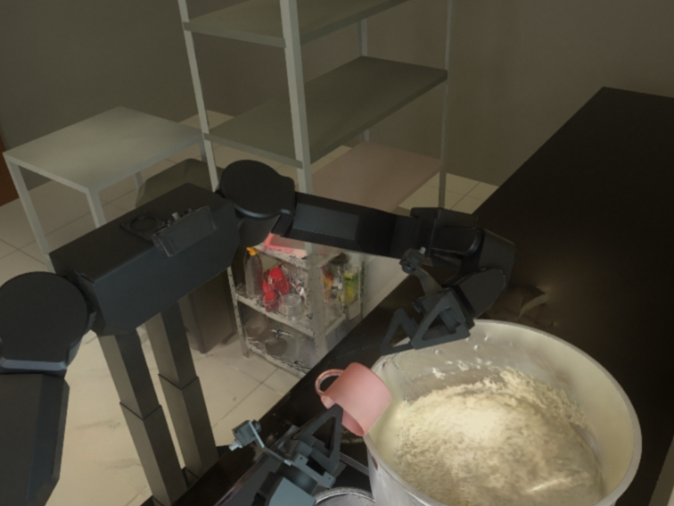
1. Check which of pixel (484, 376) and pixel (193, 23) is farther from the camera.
Pixel (193, 23)
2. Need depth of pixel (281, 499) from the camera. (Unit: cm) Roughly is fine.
Roughly 77 centimeters
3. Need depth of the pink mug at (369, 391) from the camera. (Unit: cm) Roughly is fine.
Roughly 80 centimeters
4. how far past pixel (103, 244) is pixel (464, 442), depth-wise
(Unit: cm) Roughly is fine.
Roughly 19 centimeters
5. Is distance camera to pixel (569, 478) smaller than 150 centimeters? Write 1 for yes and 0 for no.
1
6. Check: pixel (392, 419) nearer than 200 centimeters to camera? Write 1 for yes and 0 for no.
1
